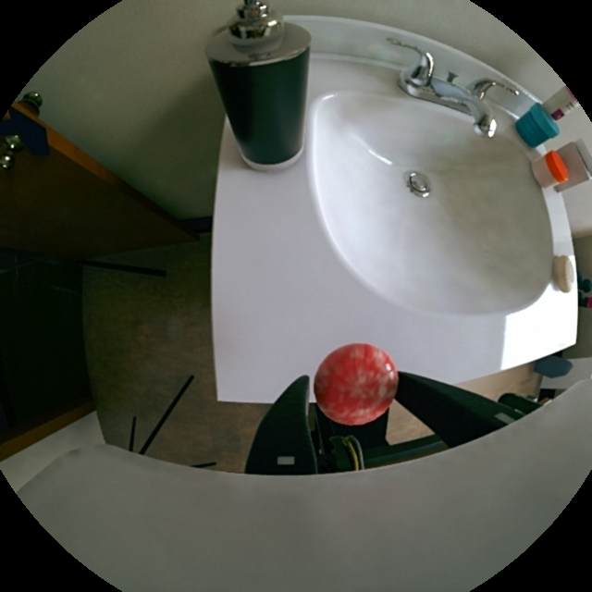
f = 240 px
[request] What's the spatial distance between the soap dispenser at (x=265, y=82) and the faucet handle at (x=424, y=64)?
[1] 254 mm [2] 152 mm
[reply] 1
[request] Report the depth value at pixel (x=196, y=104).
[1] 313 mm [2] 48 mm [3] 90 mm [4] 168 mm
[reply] 1
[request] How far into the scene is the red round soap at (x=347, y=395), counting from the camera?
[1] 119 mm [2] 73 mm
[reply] 1
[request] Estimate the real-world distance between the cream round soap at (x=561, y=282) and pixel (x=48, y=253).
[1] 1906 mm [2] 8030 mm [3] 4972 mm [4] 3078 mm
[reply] 1
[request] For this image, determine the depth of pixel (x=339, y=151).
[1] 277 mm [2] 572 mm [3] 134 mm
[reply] 1
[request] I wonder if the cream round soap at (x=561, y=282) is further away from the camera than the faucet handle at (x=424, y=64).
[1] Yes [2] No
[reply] 1
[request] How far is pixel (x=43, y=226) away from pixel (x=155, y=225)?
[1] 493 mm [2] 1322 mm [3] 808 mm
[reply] 1
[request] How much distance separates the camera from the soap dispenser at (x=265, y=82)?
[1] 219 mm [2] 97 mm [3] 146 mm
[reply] 2
